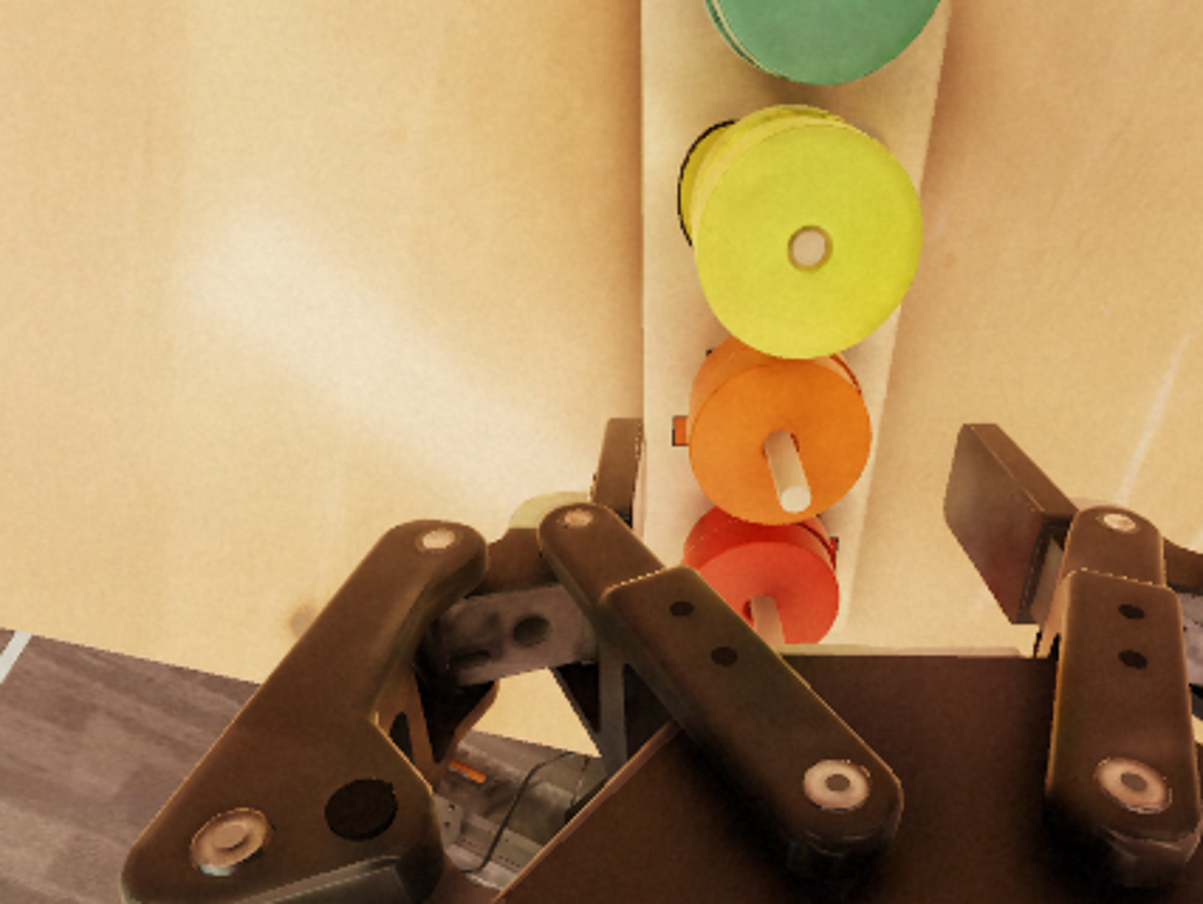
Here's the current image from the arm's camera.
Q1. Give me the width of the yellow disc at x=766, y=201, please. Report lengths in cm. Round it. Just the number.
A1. 4

